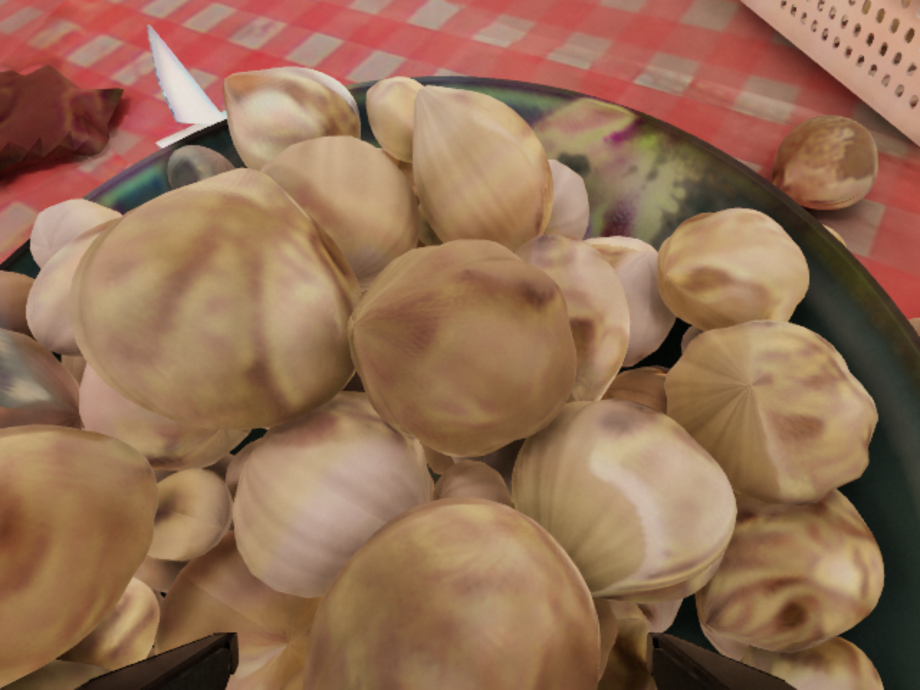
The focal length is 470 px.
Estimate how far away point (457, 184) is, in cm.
11.6
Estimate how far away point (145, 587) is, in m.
0.109
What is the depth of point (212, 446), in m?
0.119
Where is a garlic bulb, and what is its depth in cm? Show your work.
Pixel: (482, 163)
Edge pixels: (412, 165), (551, 171)
Apparent size = √((551 − 412)² + (171 − 165)²) = 139 px
Physical size ≈ 3.6 cm
Distance = focal length × physical size ÷ apparent size = 470 × 3.6 ÷ 139 = 12.2 cm
